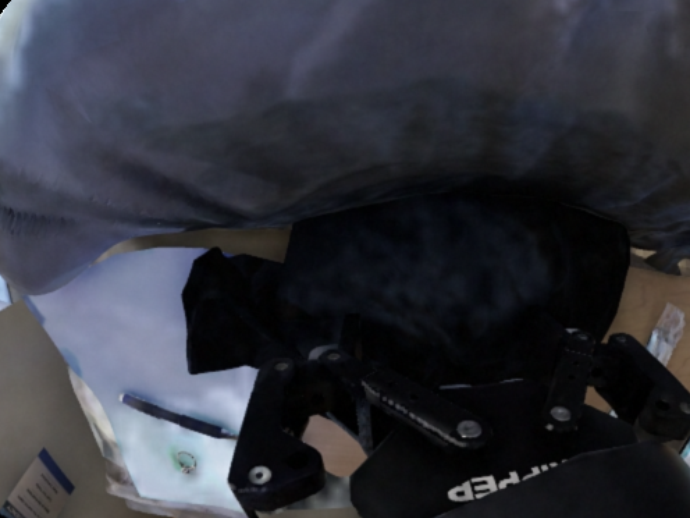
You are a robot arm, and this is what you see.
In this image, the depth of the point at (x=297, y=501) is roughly 0.06 m.
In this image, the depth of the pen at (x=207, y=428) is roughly 0.22 m.
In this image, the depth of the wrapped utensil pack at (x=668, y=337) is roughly 0.19 m.
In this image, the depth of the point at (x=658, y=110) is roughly 0.06 m.
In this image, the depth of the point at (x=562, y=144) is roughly 0.09 m.
